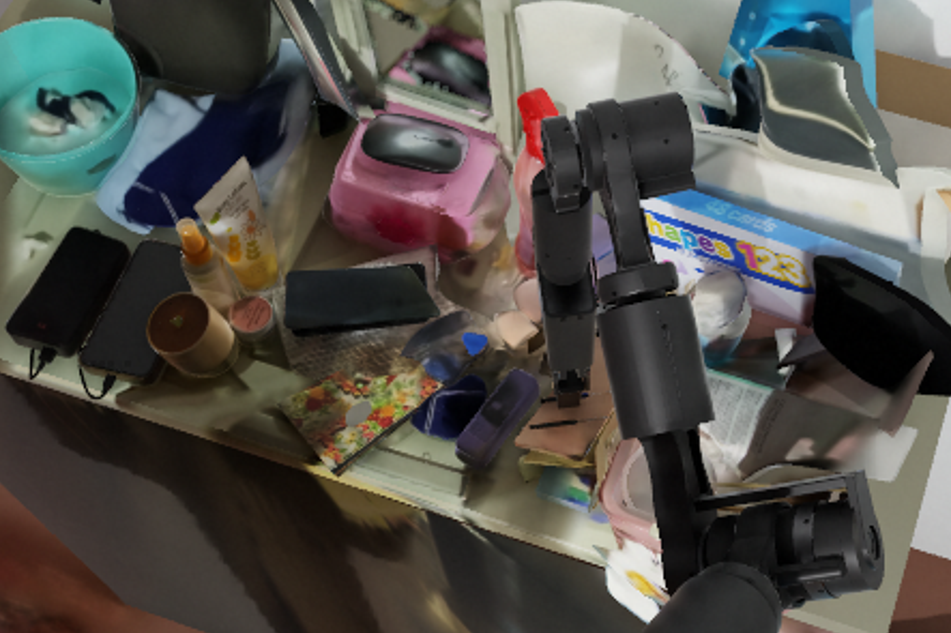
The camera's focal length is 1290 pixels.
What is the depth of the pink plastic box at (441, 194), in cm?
137.0
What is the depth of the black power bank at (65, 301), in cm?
141.4
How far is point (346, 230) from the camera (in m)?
1.418
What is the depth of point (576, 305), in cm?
104.8
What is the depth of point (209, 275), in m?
1.308
